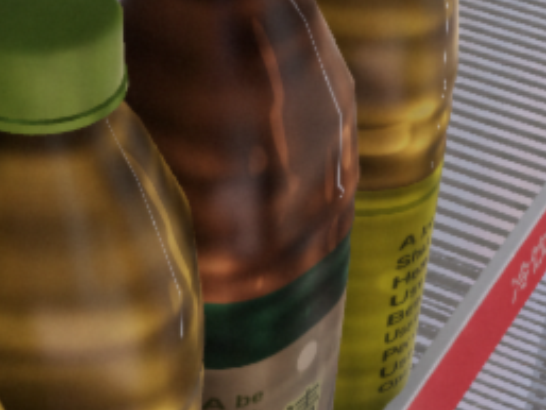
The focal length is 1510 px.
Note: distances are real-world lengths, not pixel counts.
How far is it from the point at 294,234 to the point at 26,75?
0.322 ft

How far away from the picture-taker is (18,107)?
260mm

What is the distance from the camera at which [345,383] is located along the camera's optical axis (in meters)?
0.437

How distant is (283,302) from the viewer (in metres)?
0.348

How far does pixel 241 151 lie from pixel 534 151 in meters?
0.311

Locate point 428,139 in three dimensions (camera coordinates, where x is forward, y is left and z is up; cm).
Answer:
(39.2, -4.0, 1.7)

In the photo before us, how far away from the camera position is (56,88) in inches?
10.18

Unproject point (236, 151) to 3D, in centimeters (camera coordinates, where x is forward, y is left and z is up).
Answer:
(31.9, 0.8, 1.1)

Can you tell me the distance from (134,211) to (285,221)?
64 mm

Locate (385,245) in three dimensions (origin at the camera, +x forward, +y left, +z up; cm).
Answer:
(40.8, -3.0, -1.1)

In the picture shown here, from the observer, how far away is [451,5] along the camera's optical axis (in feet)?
1.240

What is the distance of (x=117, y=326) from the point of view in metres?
0.276

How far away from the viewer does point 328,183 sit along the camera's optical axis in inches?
13.43

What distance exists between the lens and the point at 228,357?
34.9 cm

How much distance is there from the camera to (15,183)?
10.52 inches
